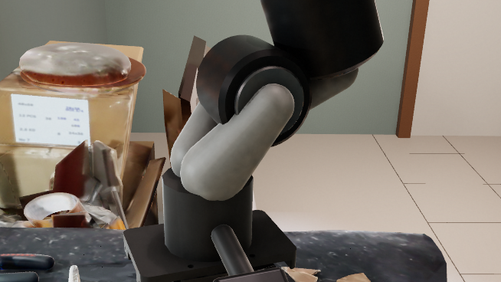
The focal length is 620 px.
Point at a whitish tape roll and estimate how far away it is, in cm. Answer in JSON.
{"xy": [50, 202], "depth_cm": 95.5}
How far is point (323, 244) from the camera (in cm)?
75.7
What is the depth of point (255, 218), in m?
0.437
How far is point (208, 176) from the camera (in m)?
0.355
